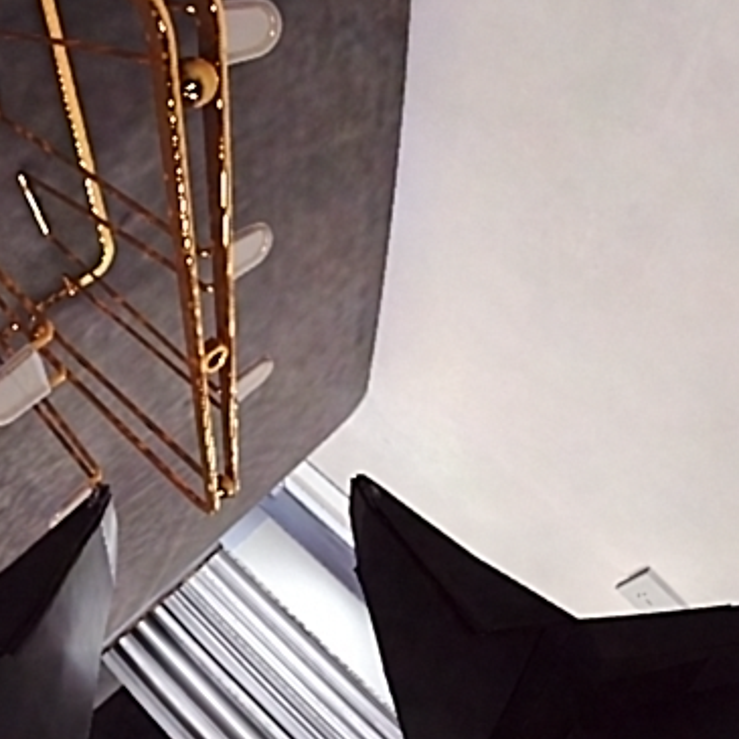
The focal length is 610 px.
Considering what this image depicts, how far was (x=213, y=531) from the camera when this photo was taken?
78.9 cm

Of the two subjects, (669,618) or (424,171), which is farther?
(424,171)

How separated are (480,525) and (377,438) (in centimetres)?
22.3

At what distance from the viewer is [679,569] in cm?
64.6

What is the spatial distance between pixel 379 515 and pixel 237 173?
34.3 cm

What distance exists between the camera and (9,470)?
376 mm

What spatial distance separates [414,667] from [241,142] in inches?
14.31

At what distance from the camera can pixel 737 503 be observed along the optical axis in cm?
52.2

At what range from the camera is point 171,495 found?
61.6cm

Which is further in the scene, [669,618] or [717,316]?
[717,316]

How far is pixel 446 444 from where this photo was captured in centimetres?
87.3

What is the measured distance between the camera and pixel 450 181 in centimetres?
54.7

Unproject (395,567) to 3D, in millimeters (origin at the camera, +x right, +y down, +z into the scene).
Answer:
(5, 33, 101)

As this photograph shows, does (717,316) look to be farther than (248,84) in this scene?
Yes

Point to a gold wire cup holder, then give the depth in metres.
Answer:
(233, 33), 0.146 metres

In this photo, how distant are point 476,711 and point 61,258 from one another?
0.326 metres

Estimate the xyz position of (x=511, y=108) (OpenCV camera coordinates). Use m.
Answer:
(0.119, -0.203, 0.449)

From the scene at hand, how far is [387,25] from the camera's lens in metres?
0.427
